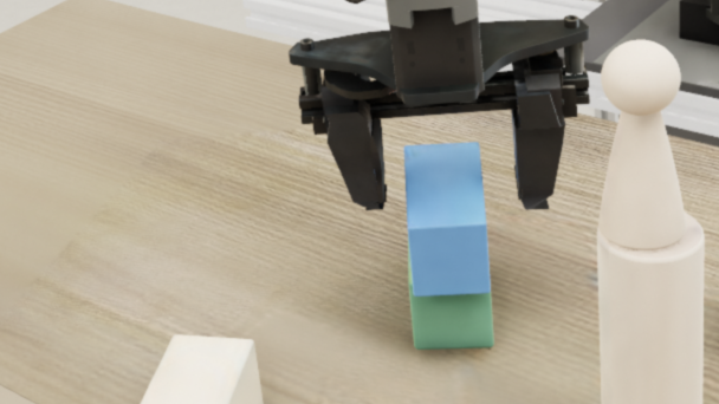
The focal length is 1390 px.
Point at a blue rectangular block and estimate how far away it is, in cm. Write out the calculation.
Position in the image: (460, 268)
Endpoints: (406, 221), (485, 217)
Span in the image = √((485 − 406)² + (221 − 217)²) = 79 px
Real span ≈ 2.7 cm
Distance from the camera = focal length × real span ÷ span in the image = 1390 × 2.7 ÷ 79 = 47.5 cm
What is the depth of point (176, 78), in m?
0.748
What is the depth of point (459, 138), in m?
0.647
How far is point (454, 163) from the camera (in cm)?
51.1
